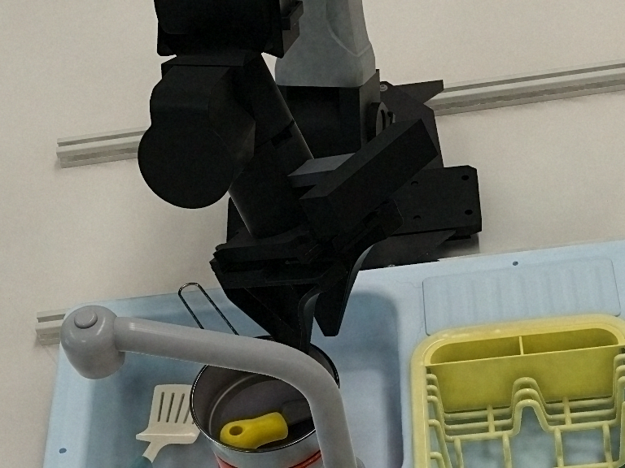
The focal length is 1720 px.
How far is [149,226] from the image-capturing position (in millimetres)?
1415

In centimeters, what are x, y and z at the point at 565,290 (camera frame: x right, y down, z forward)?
(16.9, 3.8, 115.0)

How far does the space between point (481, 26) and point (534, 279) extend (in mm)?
434

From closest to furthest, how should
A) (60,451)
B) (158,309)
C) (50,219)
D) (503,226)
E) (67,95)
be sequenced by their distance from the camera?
(60,451) < (158,309) < (503,226) < (50,219) < (67,95)

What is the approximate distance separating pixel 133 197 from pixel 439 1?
0.35m

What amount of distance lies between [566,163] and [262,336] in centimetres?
36.6

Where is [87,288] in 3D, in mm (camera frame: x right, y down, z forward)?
(-179, 44, 1373)

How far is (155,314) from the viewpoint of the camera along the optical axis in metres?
1.20

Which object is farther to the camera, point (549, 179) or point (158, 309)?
point (549, 179)

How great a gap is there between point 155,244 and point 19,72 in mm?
290

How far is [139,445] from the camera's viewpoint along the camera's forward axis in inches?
47.10

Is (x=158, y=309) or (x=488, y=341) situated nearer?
(x=488, y=341)

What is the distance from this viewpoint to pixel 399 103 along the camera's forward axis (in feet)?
4.72

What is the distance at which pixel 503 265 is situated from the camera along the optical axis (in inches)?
46.38

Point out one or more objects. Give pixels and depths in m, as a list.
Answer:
- spatula [159, 429]: 1.197 m
- yellow dish rack [525, 371]: 1.120 m

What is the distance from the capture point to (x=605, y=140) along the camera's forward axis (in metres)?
1.40

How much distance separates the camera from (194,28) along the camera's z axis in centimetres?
101.6

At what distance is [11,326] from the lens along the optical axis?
135.6 centimetres
